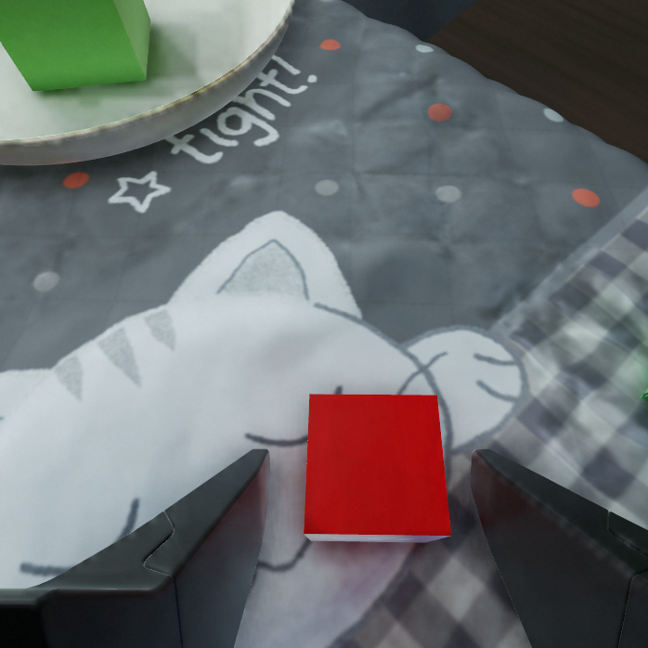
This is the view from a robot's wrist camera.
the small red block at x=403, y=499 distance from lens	0.090 metres
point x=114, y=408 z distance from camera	0.126 metres
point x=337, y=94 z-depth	0.198 metres
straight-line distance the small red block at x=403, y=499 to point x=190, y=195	0.135 metres
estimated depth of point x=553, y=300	0.144 metres
